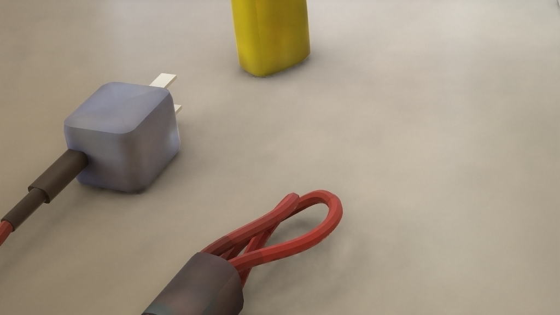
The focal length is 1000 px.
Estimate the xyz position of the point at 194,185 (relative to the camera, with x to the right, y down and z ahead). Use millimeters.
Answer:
(-29, 9, 338)

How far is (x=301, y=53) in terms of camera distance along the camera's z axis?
402mm

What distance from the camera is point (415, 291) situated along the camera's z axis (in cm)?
28.2

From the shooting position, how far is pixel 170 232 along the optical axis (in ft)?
1.039

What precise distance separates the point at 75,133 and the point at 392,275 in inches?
4.57

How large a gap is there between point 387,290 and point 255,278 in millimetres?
39

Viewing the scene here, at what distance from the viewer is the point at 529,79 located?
0.377m

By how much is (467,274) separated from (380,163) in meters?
0.064

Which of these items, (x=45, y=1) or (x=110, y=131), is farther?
(x=45, y=1)

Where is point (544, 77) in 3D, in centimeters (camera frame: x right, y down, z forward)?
(9.9, -3.0, 37.7)

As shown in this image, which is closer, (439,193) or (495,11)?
(439,193)

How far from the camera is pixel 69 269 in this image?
305mm

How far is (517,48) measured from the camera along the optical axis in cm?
39.8

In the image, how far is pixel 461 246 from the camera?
0.975 ft

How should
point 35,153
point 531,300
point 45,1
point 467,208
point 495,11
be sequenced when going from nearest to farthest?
point 531,300
point 467,208
point 35,153
point 495,11
point 45,1

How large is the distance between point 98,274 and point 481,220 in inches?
4.62

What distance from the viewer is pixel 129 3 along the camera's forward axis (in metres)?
0.472
